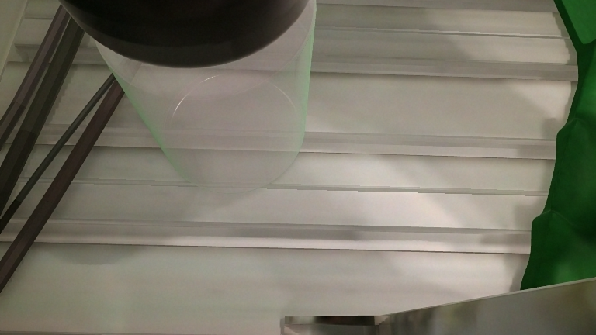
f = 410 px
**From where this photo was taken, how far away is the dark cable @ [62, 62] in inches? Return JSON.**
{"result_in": 7.2}

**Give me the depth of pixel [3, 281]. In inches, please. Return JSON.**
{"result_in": 6.2}

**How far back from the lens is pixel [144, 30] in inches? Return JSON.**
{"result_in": 3.0}

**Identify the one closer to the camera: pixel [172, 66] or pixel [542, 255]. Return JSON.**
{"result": "pixel [172, 66]"}

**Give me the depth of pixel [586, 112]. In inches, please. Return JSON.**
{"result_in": 7.4}

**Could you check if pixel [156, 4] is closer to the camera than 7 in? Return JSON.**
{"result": true}

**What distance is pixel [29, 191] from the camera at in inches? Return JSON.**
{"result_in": 6.9}

